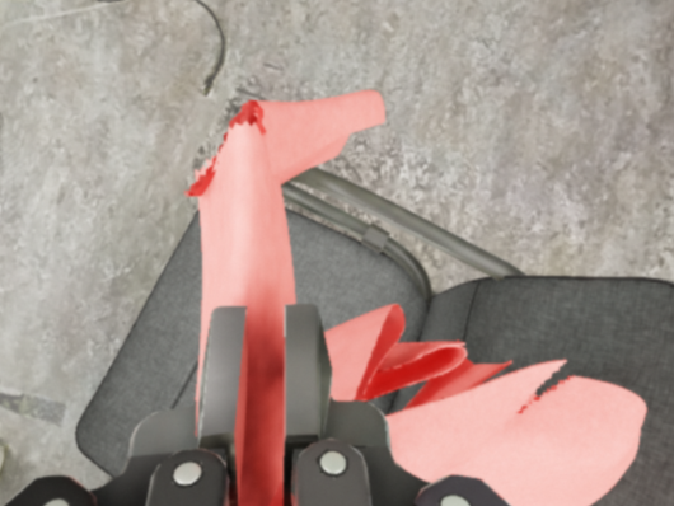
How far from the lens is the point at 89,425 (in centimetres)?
99.8

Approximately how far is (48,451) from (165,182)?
26.52 inches

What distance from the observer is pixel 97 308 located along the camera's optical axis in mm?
1448

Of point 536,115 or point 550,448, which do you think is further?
point 536,115

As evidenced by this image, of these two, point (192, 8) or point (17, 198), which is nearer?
point (17, 198)

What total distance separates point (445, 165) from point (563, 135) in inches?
11.69

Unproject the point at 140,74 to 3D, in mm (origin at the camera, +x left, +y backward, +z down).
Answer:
(478, -1538, -435)

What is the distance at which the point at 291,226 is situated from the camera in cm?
103.4

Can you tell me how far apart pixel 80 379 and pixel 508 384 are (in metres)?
1.384

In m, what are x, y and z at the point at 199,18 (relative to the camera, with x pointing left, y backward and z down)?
(0.340, -1.573, -0.577)

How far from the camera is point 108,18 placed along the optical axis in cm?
155.1

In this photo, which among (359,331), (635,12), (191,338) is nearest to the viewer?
(359,331)

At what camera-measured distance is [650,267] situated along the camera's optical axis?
1.585 meters

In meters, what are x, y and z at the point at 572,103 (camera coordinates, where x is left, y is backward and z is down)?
(-0.567, -1.628, -0.361)

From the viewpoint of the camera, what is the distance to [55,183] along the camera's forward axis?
1.480 metres

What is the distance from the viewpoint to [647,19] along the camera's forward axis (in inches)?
66.06

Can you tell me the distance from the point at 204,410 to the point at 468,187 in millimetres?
1511

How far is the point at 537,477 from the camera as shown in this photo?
0.235 meters

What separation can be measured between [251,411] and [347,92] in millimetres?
1506

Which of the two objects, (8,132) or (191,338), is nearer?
(191,338)

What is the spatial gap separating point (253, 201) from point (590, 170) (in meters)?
1.600

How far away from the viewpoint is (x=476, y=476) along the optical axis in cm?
23.0

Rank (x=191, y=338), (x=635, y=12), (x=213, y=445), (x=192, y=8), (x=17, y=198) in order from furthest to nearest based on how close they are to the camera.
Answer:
(x=635, y=12)
(x=192, y=8)
(x=17, y=198)
(x=191, y=338)
(x=213, y=445)
